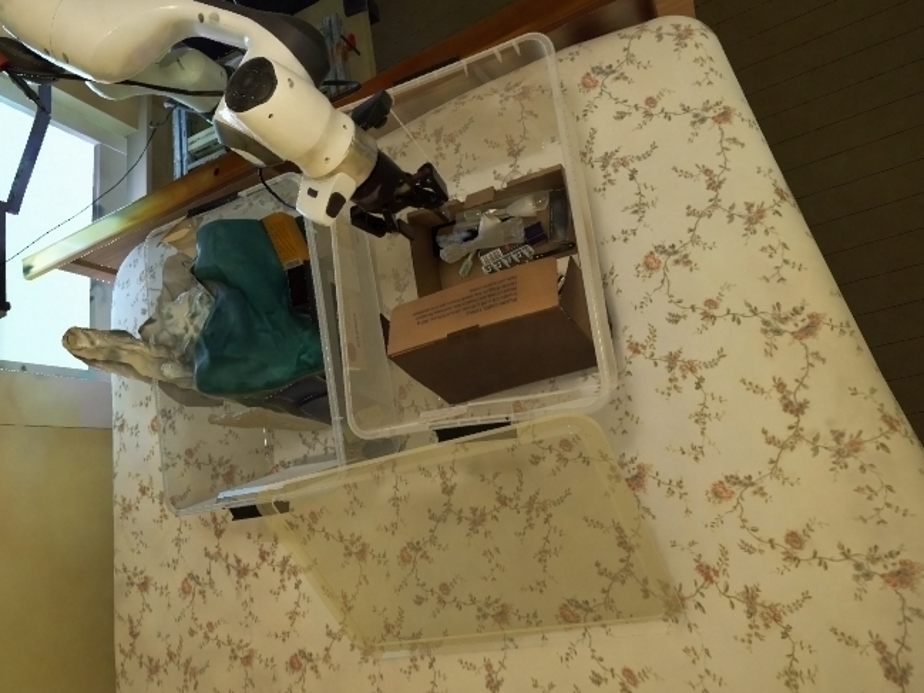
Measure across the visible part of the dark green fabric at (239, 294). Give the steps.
Actual span ≈ 39.3 cm
Endpoints: (219, 219), (277, 429)
Span in the image = √((277 − 219)² + (429 − 219)²) = 218 px
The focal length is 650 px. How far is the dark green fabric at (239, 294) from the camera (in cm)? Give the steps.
Distance = focal length × actual span ÷ span in the image = 650 × 39.3 ÷ 218 = 117.2 cm
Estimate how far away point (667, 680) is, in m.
0.920
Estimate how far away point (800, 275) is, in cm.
92.4
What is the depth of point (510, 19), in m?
1.154
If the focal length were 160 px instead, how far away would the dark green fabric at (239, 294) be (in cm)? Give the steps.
Distance = focal length × actual span ÷ span in the image = 160 × 39.3 ÷ 218 = 28.8 cm
